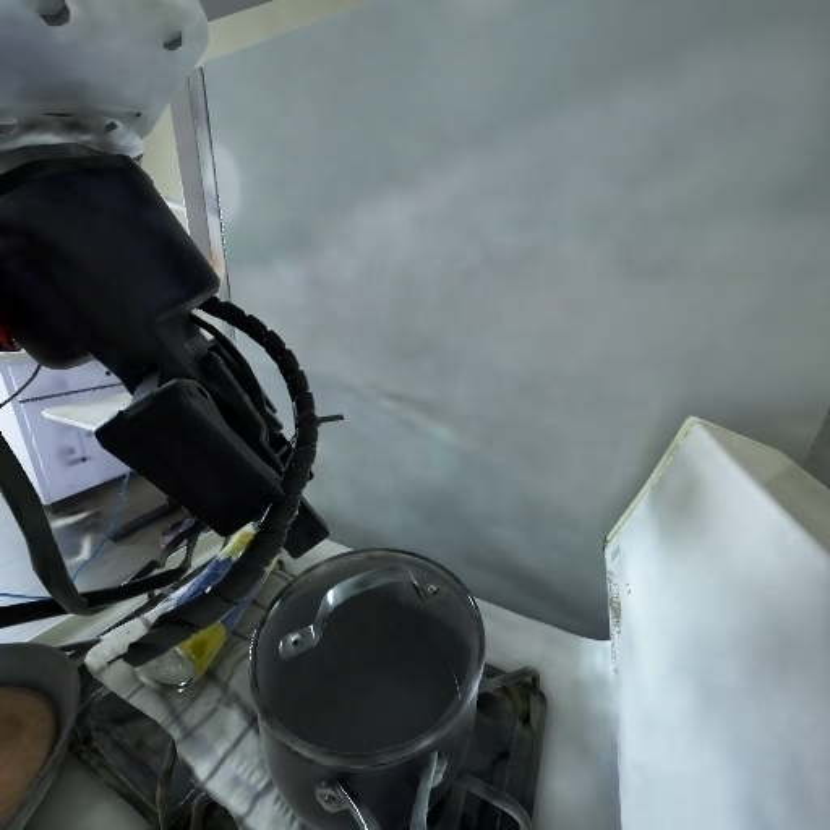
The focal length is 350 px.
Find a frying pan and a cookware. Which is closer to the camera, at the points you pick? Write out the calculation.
Frying pan: at (44, 675), depth ≈ 31.0 cm
Cookware: at (407, 670), depth ≈ 22.0 cm
Compare the depths: 22.0 < 31.0
Closer to the camera: cookware
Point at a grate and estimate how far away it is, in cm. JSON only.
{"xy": [93, 761], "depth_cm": 27.2}
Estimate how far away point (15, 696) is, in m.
0.299
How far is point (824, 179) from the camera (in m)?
0.244
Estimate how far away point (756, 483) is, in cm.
17.7
